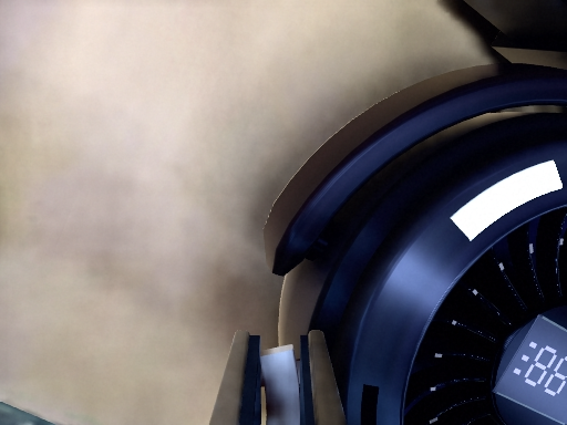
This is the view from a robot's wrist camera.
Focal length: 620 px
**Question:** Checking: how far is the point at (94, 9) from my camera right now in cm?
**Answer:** 23.4 centimeters

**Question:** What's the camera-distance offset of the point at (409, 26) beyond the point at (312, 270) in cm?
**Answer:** 5.3 centimeters

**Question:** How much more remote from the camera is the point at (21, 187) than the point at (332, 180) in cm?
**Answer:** 3.3 centimeters

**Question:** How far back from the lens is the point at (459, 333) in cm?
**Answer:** 23.7 centimeters

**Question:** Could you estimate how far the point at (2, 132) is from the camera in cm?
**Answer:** 23.4 centimeters

